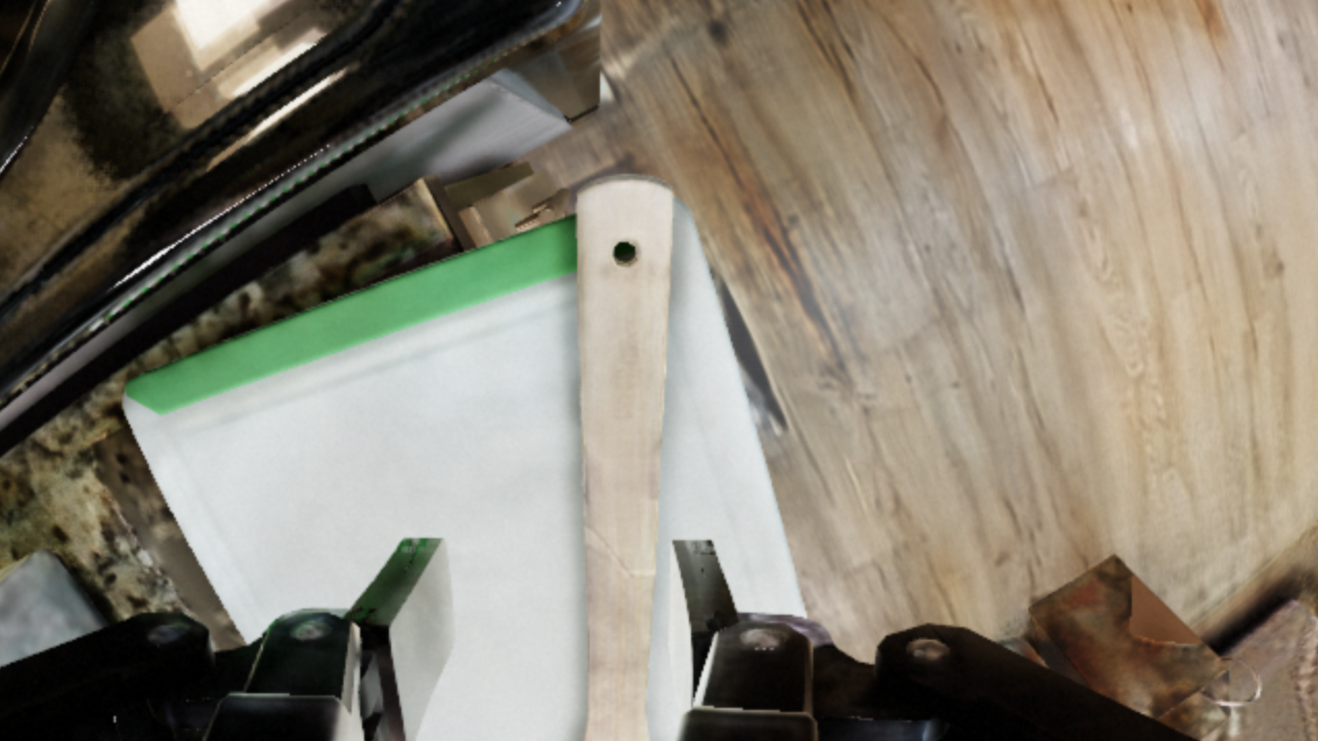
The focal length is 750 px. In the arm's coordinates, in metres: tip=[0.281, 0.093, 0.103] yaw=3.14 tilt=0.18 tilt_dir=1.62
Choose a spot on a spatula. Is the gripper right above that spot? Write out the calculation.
Spatula: at (621, 528)
Spot straight below the gripper: (571, 403)
Gap right in the image ≈ 0.015 m
Gap up in the image ≈ -0.039 m
Image right, in the arm's axes = (cos(yaw), sin(yaw)) = (cos(3.14), sin(3.14)) = (-1.000, 0.002)
Image up, in the arm's axes = (-sin(yaw), cos(yaw)) = (-0.002, -1.000)
Move = gap right × image right + gap up × image up = 0.015 × (-1.000, 0.002) + (-0.039) × (-0.002, -1.000) = (-0.015, 0.039) m
New position = tip + move = (0.281, 0.093) + (-0.015, 0.039) = (0.266, 0.132) m
Length of the move = √((-0.015)² + 0.039²) = 0.042 m
Lined up (within 0.02 m)? 0.042 ≥ 0.02, so no
